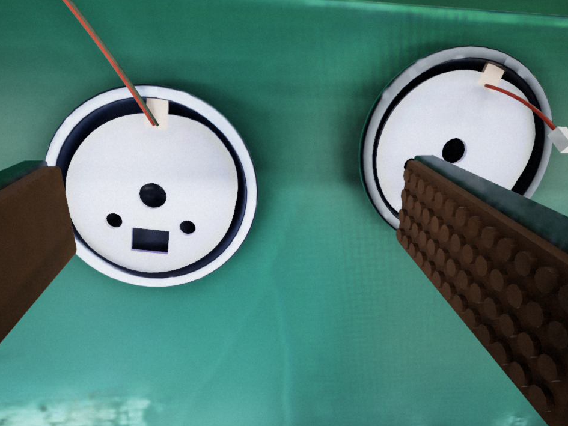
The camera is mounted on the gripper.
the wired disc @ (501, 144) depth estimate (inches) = 5.4
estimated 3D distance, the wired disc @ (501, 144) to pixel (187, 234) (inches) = 4.4
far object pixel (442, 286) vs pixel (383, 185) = pixel (383, 185)
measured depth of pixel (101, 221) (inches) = 5.2
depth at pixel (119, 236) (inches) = 5.3
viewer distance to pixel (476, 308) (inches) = 2.5
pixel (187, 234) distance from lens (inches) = 5.4
